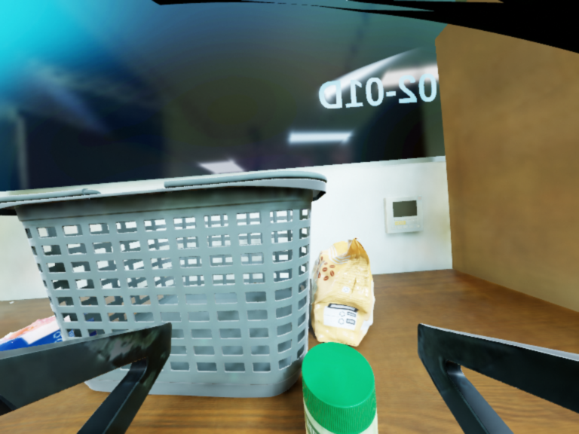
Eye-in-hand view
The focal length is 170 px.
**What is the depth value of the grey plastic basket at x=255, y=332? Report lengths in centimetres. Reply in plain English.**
30.7 cm.

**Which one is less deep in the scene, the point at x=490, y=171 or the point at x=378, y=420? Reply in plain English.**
That would be the point at x=378, y=420.

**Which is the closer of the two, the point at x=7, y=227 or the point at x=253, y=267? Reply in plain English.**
Going with the point at x=253, y=267.

